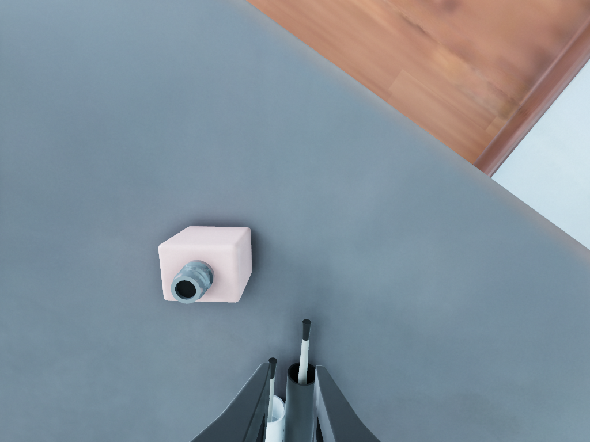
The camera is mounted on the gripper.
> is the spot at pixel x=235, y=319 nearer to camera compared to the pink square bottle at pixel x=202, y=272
nope
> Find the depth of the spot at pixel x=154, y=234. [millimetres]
Roughly 142 millimetres.
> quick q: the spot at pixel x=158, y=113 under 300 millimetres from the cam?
yep
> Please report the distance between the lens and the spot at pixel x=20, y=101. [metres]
0.129 metres, roughly.
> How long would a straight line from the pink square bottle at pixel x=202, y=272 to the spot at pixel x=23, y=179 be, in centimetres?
Somewhere around 11.1 centimetres.
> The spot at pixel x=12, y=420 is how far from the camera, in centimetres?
Roughly 17.4 centimetres from the viewpoint.
